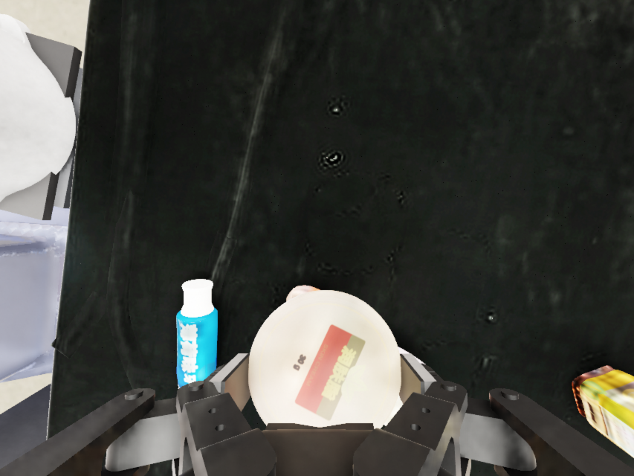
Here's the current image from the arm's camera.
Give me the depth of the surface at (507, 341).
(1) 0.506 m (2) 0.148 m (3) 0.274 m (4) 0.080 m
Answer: 3
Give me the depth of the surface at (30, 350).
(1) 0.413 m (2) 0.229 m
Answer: 1
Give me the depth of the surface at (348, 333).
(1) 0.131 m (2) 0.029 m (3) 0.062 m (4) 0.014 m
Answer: 1
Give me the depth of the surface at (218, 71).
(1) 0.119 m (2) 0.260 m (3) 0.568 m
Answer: 2
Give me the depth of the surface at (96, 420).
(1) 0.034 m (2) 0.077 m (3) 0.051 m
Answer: 2
